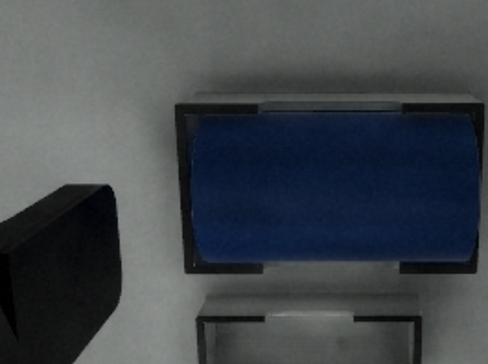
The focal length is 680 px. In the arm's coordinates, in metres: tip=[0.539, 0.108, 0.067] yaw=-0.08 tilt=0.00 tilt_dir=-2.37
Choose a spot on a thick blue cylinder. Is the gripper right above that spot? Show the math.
Thick blue cylinder: pixel (429, 201)
Where the gripper would land: (337, 210)
Error right in the image ≈ 0.019 m
Error up in the image ≈ 0.002 m
Image right, in the arm's axes = (cos(yaw), sin(yaw)) = (cos(-0.08), sin(-0.08)) = (0.997, -0.080)
Image up, in the arm's axes = (-sin(yaw), cos(yaw)) = (0.080, 0.997)
Move = error right × image right + error up × image up = 0.019 × (0.997, -0.080) + 0.002 × (0.080, 0.997) = (0.019, 0.000) m
New position = tip + move = (0.539, 0.108) + (0.019, 0.000) = (0.558, 0.108) m
Distance to move = √(0.019² + 0.000²) = 0.019 m
Lined up (within 0.02 m)? 0.019 < 0.02, so yes
